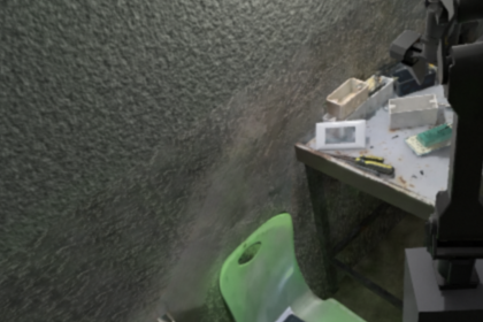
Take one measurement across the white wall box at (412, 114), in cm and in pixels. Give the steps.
True size ≈ 7.8 cm
Edges: (411, 96), (414, 126)
Size in the image = √((414 − 411)² + (126 − 96)²) = 30 px
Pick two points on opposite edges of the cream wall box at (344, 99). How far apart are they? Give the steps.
True size ≈ 11.9 cm
Edges: (328, 113), (366, 82)
Size in the image = √((366 − 328)² + (113 − 82)²) = 49 px
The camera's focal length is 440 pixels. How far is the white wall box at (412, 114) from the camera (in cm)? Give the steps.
Distance from the camera = focal length × true size ÷ size in the image = 440 × 7.8 ÷ 30 = 114.4 cm
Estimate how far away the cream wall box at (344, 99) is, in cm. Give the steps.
Distance from the camera = focal length × true size ÷ size in the image = 440 × 11.9 ÷ 49 = 106.9 cm
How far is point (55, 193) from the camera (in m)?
0.787
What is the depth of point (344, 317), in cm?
123.7
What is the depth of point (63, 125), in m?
0.741
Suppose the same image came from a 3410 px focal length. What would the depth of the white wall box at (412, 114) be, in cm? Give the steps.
Distance from the camera = focal length × true size ÷ size in the image = 3410 × 7.8 ÷ 30 = 886.6 cm
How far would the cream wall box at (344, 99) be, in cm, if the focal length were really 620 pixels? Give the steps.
Distance from the camera = focal length × true size ÷ size in the image = 620 × 11.9 ÷ 49 = 150.6 cm
